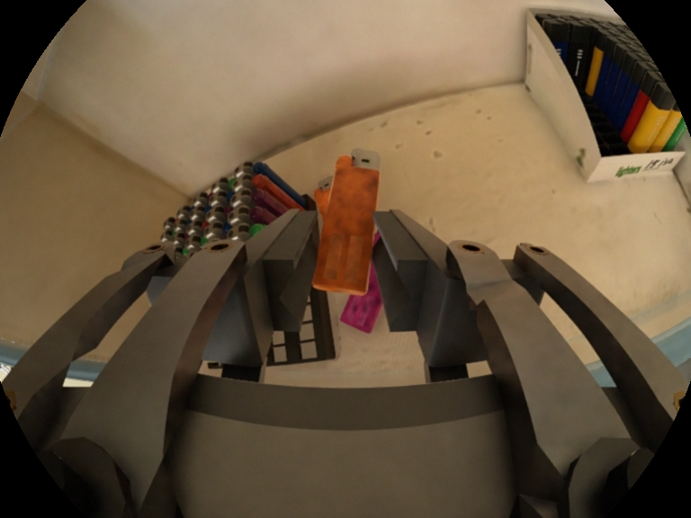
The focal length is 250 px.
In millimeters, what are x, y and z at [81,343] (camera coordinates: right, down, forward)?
(-35, 11, 19)

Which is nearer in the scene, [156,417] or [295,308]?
[156,417]

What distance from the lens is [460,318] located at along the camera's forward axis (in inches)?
1.90

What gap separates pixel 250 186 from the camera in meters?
0.16

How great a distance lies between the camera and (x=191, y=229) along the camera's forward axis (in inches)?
6.48

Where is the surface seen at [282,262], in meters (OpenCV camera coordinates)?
(-0.014, 0.001, 0.057)

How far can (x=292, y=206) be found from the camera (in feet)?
0.61

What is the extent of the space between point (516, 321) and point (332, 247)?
88 millimetres

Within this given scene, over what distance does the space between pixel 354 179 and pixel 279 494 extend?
0.12 meters

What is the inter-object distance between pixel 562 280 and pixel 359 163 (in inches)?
4.29

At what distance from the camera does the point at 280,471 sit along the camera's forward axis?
14 millimetres

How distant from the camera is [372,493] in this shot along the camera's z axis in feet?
0.04

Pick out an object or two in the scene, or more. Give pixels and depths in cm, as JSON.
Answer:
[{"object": "orange lighter", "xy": [357, 235], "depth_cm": 11.0}]

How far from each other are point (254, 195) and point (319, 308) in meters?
0.09

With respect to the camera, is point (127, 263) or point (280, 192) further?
point (280, 192)

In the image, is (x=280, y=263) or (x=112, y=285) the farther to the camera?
(x=280, y=263)

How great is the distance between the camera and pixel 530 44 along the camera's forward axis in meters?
0.12

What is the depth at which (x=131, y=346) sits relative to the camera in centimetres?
1.9
